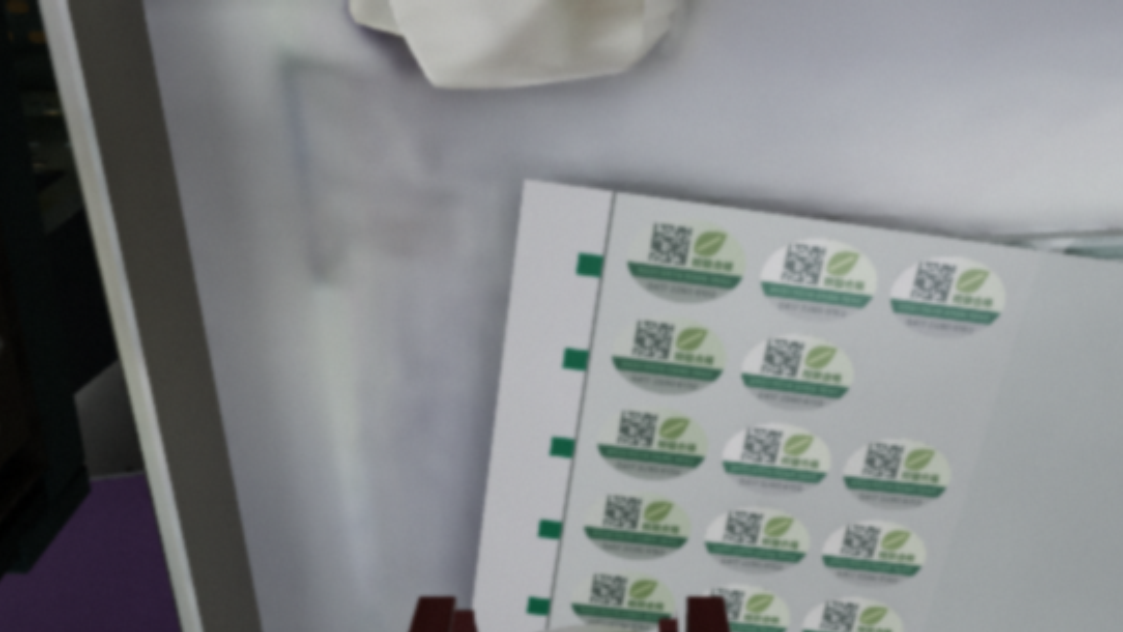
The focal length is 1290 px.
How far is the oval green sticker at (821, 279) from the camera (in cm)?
25.6
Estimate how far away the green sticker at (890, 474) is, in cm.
27.5
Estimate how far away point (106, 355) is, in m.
1.180
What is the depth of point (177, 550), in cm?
25.5
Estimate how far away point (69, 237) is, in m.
1.129
